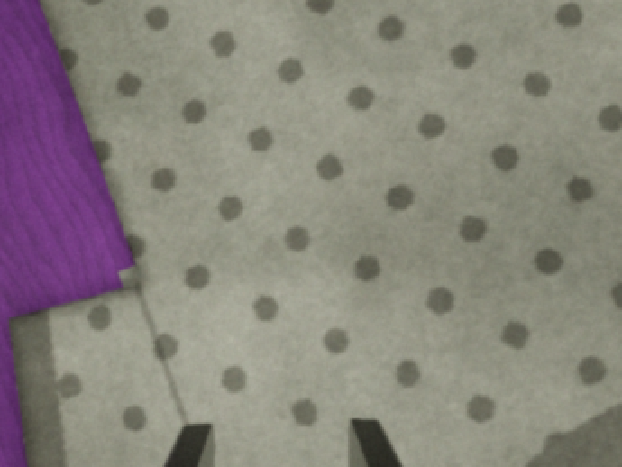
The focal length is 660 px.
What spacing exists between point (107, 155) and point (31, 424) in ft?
0.31

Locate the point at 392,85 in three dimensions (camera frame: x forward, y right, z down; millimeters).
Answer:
(222, 27, -49)

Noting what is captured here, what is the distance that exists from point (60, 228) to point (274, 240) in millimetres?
78

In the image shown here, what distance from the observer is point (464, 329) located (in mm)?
212

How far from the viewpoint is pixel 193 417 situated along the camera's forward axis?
0.707 feet

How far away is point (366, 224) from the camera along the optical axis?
8.58 inches

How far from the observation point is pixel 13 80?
0.775 ft

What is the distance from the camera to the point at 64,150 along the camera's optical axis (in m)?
0.23

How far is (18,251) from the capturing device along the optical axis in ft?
0.75

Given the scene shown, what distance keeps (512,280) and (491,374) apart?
1.20 inches

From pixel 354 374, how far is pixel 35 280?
116 mm

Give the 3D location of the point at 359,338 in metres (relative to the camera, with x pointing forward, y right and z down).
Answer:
(0.214, 0.016, 0.034)

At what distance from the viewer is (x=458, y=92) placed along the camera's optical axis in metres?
0.22

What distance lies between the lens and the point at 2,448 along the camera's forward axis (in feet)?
0.73

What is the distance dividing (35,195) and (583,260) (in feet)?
0.61

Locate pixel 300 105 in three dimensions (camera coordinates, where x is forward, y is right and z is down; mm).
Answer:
(223, -4, -43)

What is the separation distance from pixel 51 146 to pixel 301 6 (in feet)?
0.33

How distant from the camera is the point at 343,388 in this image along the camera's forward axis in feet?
0.70
